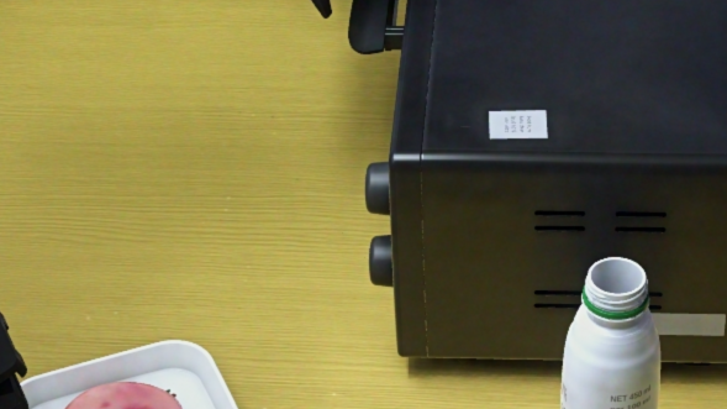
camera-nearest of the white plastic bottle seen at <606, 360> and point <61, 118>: the white plastic bottle seen at <606, 360>
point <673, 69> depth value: 1.53 metres
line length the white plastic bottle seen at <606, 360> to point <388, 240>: 0.23 metres
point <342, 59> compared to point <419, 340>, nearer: point <419, 340>
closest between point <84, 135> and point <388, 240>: point <388, 240>
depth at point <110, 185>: 1.77 metres
